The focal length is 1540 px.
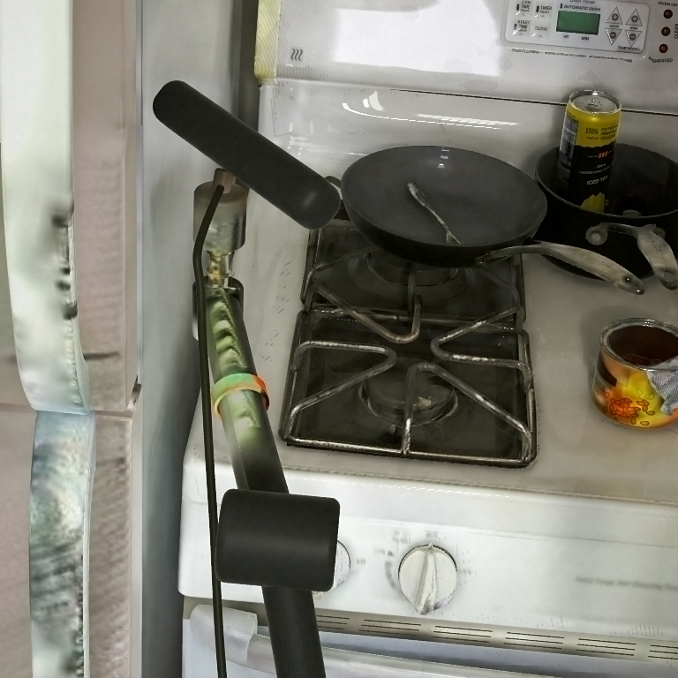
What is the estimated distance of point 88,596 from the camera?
1.22m

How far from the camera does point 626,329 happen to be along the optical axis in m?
1.40

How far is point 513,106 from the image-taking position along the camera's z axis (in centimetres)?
168.7

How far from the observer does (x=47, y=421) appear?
1.13 metres

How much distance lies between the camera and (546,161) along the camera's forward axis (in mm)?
1621

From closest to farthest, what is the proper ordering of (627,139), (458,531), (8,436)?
(8,436) < (458,531) < (627,139)

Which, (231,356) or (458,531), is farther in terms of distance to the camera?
(458,531)

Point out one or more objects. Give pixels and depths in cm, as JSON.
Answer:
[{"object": "spoon", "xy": [418, 194], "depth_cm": 159.6}, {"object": "burner knob", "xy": [431, 561], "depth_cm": 125.6}, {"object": "stove grate", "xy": [416, 313], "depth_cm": 143.0}, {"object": "grey frying pan", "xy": [492, 232], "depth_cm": 155.8}]

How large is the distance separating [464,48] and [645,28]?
188 mm

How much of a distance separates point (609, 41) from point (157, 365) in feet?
2.09

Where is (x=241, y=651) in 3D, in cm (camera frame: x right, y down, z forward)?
(-8.2, 26.3, 129.5)

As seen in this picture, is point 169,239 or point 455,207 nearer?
point 169,239

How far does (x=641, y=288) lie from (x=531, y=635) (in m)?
0.31

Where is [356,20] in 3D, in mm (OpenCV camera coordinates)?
(18, -331, 1606)

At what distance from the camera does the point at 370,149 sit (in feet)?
5.61

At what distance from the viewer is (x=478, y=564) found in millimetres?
1287

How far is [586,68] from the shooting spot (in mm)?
1611

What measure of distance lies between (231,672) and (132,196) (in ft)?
1.63
